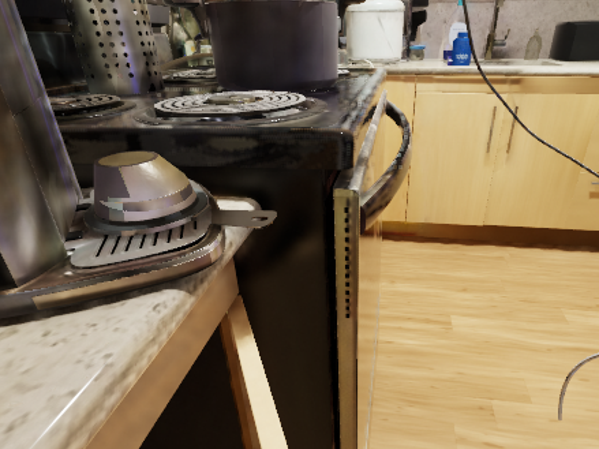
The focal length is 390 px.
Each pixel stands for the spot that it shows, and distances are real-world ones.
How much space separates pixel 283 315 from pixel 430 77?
1.534 metres

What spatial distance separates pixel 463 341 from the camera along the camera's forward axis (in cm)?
135.3

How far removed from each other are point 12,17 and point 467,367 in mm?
1364

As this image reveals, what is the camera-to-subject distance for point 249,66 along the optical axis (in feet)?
2.138

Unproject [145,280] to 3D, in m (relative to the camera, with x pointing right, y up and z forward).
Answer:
(-0.091, -0.034, 0.243)

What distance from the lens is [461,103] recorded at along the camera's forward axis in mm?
1674

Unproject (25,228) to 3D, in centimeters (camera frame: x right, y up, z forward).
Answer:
(-14.6, -0.3, 22.8)

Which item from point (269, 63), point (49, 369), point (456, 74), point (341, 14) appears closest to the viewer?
point (49, 369)

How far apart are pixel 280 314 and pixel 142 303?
23.4 centimetres

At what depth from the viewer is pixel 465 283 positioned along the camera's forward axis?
5.523ft

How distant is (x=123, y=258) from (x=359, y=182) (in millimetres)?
224

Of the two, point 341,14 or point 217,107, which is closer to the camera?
point 217,107

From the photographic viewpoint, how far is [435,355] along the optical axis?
1305 mm

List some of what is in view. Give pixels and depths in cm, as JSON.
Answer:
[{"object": "cooking pot", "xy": [238, 34], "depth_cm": 63.8}, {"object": "white rice cooker", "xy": [385, 17], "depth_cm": 169.4}, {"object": "sink cabinet door", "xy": [453, 183], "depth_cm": 182.6}, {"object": "stove oven door", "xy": [360, 180], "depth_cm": 39.1}]

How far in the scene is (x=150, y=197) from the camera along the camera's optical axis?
0.908ft

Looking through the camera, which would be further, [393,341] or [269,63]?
[393,341]

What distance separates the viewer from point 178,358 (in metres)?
0.317

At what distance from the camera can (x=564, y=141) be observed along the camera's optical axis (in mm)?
1634
